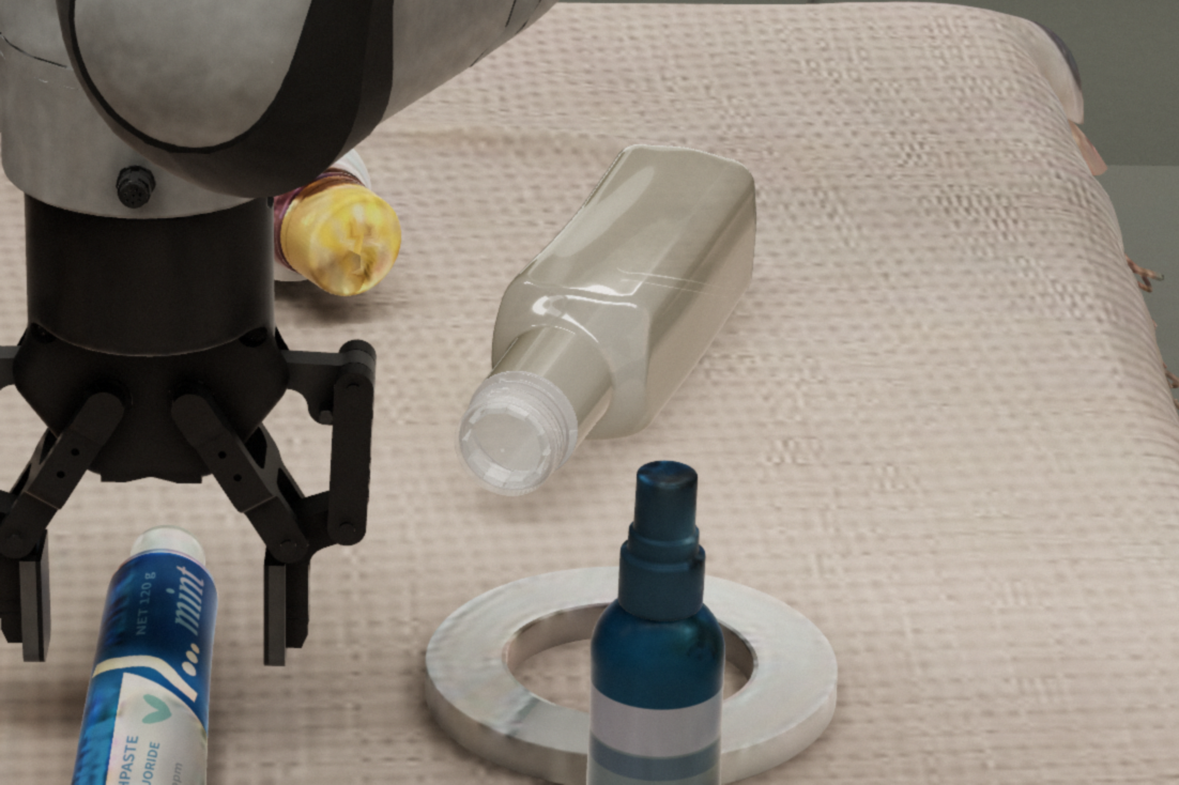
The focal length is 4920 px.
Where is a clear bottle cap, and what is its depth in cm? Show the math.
Location: (527, 452)
Opposite edges: (465, 411), (551, 473)
Size in pixels = √((551 − 465)² + (473 − 411)²) = 106 px
Actual size ≈ 3.6 cm
Distance from the camera = focal length × actual size / size in pixels = 4920 × 3.6 / 106 = 167.1 cm
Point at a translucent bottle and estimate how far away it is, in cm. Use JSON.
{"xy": [670, 265], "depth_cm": 176.6}
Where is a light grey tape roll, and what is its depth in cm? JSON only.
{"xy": [542, 739], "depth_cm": 154.1}
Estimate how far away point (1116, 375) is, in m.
1.827
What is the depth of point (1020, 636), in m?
1.640
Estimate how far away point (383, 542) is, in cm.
168.5
